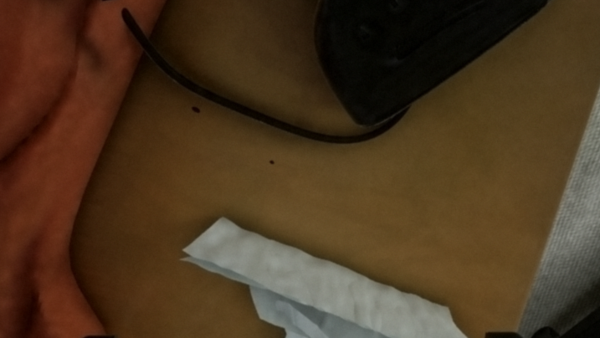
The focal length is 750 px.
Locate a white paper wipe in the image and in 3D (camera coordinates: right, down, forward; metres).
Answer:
(279, 289), at (-0.009, 0.054, 0.337)

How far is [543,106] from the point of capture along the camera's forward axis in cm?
34.5

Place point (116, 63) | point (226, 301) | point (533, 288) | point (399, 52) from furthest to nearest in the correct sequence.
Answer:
point (533, 288) → point (226, 301) → point (116, 63) → point (399, 52)

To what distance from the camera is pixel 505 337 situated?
137 mm

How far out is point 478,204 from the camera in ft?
1.195

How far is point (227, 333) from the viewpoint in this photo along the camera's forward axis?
0.403 metres

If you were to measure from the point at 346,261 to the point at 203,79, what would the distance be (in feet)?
0.379

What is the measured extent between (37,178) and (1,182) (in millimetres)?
15

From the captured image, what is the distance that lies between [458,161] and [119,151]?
16.5 centimetres

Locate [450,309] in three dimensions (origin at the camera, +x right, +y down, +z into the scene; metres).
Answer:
(0.077, 0.072, 0.386)

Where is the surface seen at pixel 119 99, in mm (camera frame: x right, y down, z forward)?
(-85, -32, 354)

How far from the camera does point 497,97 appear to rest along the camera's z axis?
0.345 meters

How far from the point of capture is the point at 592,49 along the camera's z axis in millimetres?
334

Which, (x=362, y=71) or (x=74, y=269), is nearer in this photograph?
(x=362, y=71)

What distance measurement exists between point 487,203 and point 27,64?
0.711 ft

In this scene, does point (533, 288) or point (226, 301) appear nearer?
point (226, 301)

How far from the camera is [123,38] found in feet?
1.066

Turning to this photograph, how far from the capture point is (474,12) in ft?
0.943

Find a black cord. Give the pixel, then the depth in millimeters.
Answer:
[159, 60], 335 millimeters
